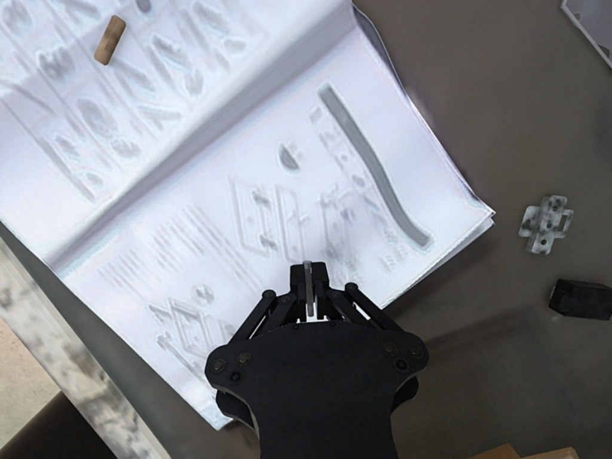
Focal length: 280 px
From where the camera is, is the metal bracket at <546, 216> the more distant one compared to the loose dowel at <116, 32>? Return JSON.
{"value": true}

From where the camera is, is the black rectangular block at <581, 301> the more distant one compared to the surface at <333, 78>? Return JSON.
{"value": true}

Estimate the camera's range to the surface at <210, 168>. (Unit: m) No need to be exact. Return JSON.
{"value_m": 0.20}

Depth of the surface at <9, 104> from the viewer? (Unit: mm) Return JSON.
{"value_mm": 186}

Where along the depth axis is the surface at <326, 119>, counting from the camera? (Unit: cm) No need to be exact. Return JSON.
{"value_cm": 20}

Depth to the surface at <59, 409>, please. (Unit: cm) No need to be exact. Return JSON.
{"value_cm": 34}

